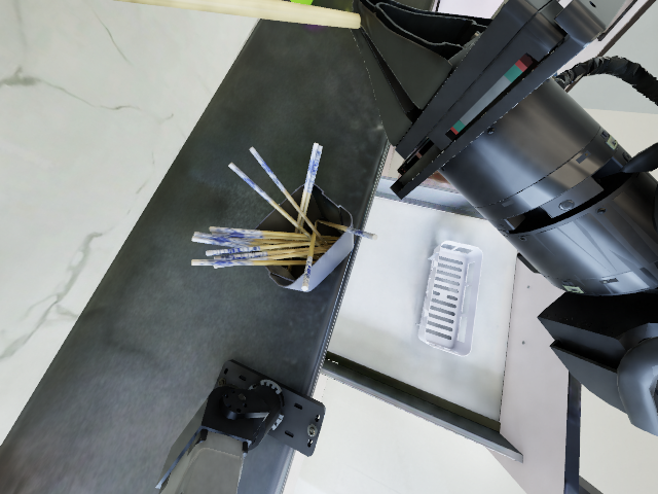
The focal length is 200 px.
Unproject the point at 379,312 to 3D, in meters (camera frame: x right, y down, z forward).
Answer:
(0.140, 0.180, 0.545)

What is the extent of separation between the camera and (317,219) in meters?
0.435

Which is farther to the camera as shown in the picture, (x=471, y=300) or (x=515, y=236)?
(x=471, y=300)

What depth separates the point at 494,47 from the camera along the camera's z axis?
2.72 inches

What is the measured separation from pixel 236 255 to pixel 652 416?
1.120 feet

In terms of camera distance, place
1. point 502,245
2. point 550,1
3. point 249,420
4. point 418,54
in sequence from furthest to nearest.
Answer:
point 502,245
point 249,420
point 418,54
point 550,1

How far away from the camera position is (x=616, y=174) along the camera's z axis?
0.295 feet

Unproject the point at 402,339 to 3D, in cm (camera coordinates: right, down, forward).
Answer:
(19.2, 24.1, 51.9)

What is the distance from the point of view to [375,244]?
1.973ft

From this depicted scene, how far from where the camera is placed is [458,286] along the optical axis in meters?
0.530

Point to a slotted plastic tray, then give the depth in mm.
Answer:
(471, 256), 525 mm

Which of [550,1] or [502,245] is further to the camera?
[502,245]

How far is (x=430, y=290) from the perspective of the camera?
19.35 inches

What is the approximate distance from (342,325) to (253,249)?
0.365 m

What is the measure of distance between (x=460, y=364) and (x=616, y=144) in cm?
55.6

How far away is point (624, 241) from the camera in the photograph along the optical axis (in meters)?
0.087

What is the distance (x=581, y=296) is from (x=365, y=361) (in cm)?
48.4

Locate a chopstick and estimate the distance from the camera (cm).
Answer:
(258, 254), 29.5 cm

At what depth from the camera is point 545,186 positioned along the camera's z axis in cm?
9.1
